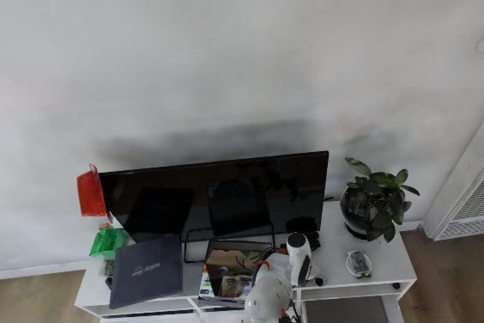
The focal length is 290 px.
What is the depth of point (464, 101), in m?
1.26
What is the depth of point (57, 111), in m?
1.12
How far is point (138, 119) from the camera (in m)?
1.19
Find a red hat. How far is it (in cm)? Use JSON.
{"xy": [90, 208], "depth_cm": 111.1}
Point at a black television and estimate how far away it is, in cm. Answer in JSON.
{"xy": [133, 198], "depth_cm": 123.5}
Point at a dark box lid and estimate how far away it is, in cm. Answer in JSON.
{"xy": [154, 271], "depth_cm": 133.9}
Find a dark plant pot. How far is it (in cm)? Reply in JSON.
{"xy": [372, 217], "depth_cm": 123.0}
